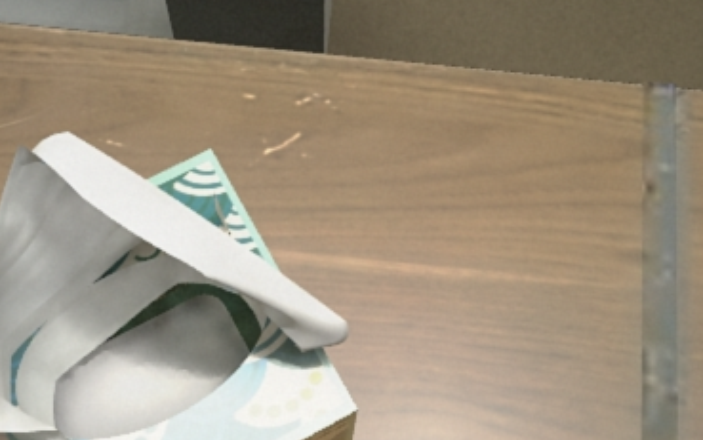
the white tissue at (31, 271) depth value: 15.4 in
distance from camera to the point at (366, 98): 23.5 in
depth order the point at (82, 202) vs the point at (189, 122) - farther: The point at (189, 122)
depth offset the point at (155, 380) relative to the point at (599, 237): -5.3 in
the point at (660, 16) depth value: 64.3 in
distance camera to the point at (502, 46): 63.4 in
